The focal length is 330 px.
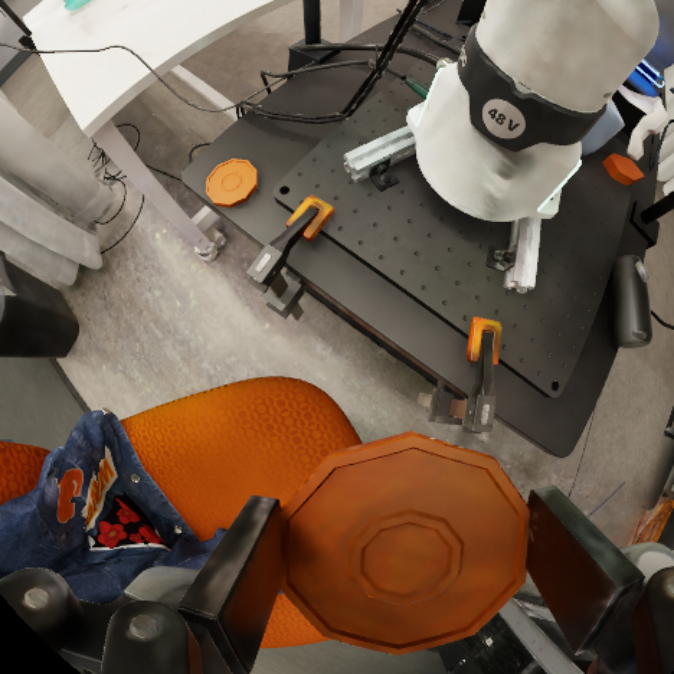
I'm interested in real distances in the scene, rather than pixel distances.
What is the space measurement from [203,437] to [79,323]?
107.8cm

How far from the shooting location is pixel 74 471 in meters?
0.324

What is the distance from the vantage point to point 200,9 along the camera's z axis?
40.6 cm

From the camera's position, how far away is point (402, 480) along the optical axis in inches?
2.72

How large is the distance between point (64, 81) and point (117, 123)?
112.4cm

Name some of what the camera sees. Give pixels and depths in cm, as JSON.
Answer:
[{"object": "black rounded cylinder", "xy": [625, 307], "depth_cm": 27.9}, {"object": "orange disc", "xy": [372, 523], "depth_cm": 6.7}]

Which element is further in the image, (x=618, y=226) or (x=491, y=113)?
(x=618, y=226)

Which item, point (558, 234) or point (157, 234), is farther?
point (157, 234)

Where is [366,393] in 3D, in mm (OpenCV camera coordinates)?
(91, 181, 1041)

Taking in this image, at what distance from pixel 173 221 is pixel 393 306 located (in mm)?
742

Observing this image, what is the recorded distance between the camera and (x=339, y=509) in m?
0.069

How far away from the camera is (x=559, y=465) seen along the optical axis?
3.230 feet

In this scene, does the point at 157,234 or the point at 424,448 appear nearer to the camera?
the point at 424,448

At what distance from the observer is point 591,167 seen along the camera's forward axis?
12.81 inches

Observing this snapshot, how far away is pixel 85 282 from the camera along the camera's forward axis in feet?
3.641

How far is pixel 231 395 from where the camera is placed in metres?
0.482

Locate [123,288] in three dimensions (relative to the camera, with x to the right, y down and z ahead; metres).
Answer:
(-0.836, -0.156, 1.102)

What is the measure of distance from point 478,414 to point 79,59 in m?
1.009
